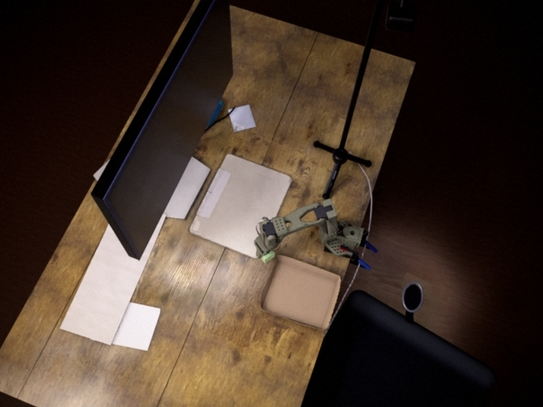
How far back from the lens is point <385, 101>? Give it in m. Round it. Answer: 1.9 m
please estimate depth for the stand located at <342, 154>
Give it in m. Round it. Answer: 1.7 m
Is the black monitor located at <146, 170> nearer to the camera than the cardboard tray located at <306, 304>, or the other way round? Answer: The black monitor
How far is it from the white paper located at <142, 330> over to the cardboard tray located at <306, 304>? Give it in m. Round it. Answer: 0.5 m
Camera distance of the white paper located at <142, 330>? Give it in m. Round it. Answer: 1.6 m
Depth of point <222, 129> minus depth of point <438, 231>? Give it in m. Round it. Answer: -0.5 m
